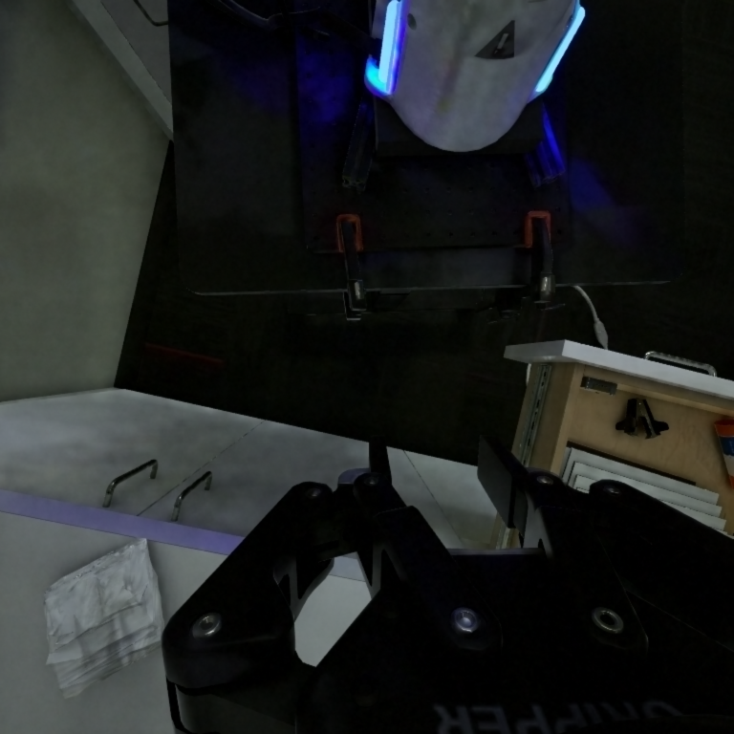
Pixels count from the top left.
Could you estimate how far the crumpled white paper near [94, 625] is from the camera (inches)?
11.6 inches from the camera.
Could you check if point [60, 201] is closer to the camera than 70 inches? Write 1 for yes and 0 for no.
1
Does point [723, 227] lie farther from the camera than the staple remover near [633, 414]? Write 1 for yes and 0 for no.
1
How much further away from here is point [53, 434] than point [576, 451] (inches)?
Depth difference is 3.5 inches.
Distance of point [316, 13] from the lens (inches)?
It's 14.6 inches away.
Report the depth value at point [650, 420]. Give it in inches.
20.1 inches.
